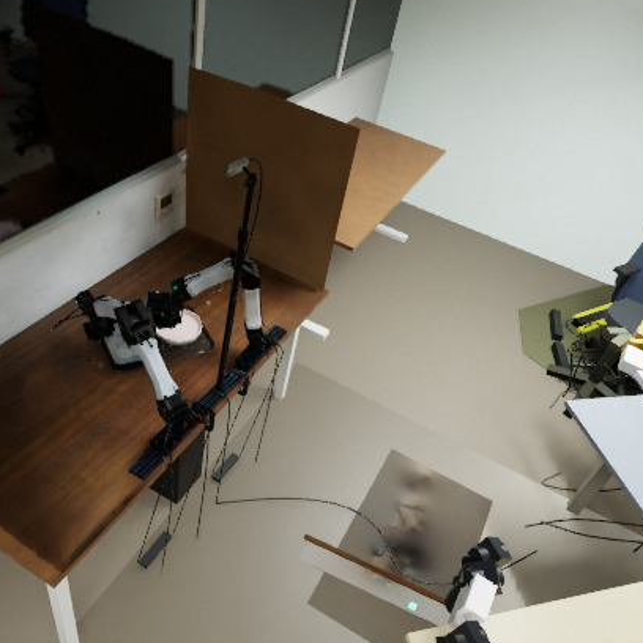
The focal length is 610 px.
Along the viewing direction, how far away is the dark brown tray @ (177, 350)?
2.34 m

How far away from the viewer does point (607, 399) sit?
2.62 m

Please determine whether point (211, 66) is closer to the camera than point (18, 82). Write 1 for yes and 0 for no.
0

